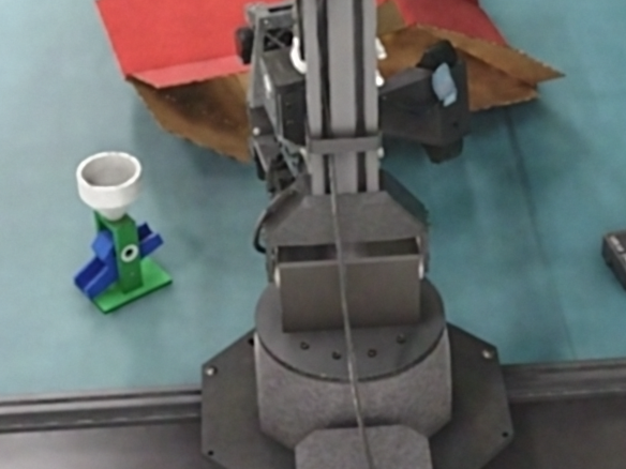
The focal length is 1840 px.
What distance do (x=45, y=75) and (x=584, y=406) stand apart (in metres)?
0.605

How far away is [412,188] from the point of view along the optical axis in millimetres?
1475

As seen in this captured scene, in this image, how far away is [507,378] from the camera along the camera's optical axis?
50.30 inches

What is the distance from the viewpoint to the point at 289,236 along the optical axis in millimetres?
1131

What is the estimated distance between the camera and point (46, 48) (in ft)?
5.450

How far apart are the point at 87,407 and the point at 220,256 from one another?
0.649 feet

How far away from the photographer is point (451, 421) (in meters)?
1.218

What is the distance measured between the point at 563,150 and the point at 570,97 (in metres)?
0.077

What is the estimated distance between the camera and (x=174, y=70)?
1453 millimetres

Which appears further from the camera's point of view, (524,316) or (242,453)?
(524,316)

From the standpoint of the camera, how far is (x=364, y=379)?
1.146 meters

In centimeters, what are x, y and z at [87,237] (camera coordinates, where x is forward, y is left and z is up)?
(144.1, 17.7, -0.2)

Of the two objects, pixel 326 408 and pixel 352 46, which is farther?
pixel 326 408

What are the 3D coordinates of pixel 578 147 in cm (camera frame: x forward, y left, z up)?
(151.2, -21.7, 7.1)

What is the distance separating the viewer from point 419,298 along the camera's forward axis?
1167 millimetres

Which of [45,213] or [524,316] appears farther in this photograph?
[45,213]

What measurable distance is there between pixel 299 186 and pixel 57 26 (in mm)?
628
